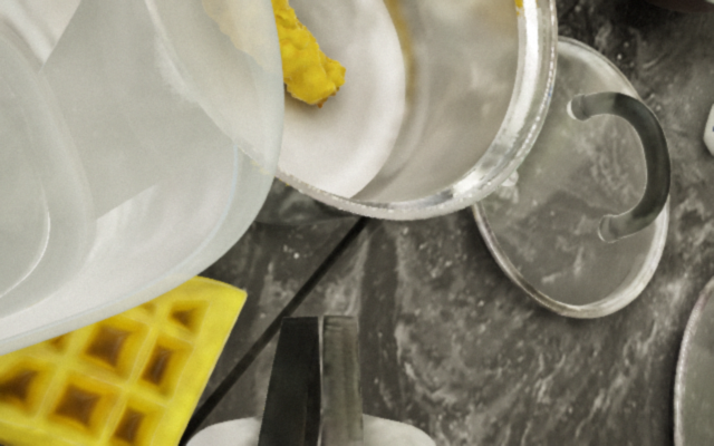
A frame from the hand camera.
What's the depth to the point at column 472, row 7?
337 mm.
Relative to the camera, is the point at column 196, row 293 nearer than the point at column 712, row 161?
Yes.
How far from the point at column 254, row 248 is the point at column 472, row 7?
148 mm.
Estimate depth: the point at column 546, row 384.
411 mm.
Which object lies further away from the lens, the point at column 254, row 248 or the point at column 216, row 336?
The point at column 254, row 248.
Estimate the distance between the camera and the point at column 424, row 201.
267 mm.
